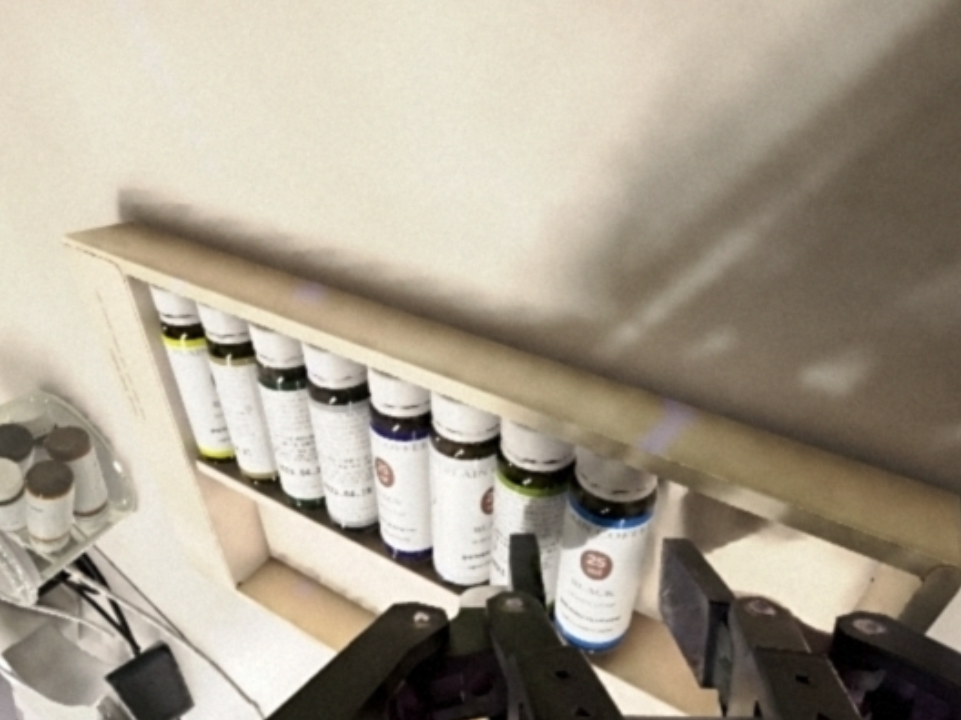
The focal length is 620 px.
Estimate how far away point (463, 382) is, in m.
0.157
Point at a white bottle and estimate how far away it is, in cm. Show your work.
Position in the image: (603, 584)
Endpoints: (560, 557), (640, 573)
Size in pixels = sqrt((640 - 560)^2 + (573 - 557)^2) = 82 px
True size ≈ 2.3 cm
Depth = focal length * true size / size in pixels = 620 * 2.3 / 82 = 17.4 cm
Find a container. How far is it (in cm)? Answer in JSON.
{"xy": [68, 466], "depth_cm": 35.7}
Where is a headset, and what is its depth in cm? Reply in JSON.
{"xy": [10, 631], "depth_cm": 59.8}
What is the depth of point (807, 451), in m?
0.143
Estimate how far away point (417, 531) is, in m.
0.211
